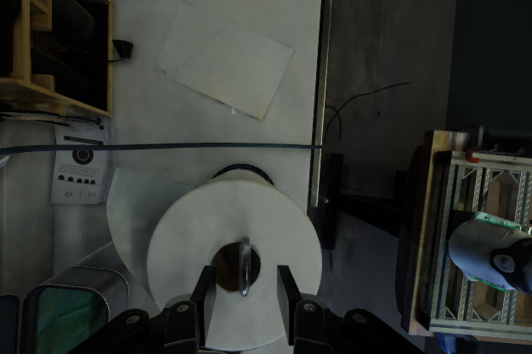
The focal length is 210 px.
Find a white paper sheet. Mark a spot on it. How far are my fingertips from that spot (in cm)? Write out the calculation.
Where the fingertips would meet: at (246, 279), depth ≈ 13.5 cm
White paper sheet: at (197, 36), depth ≈ 46.9 cm
Forward = object depth − fingertip depth = 46.9 − 13.5 = 33.4 cm
Right of the fingertips ≈ -11.2 cm
Down from the fingertips ≈ -38.3 cm
Distance = √(forward² + right² + down²) = √(33.4² + (-11.2)² + (-38.3)²) = 52.0 cm
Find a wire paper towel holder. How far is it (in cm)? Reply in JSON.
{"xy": [245, 277], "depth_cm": 13.6}
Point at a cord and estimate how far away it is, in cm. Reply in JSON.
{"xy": [2, 152], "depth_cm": 26.3}
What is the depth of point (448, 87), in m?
1.36
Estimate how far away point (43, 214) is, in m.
0.45
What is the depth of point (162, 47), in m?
0.47
